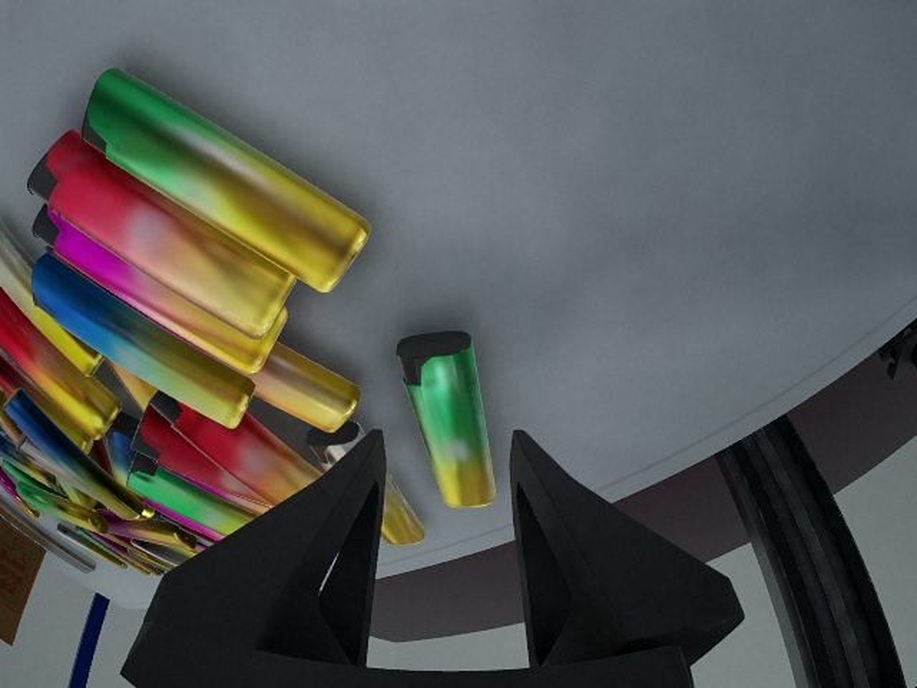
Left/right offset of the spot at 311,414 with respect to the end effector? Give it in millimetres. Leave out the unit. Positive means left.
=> +42
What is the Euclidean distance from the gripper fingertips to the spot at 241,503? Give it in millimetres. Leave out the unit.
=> 98
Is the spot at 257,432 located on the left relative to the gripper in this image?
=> Yes
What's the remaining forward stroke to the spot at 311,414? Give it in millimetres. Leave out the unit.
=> 9
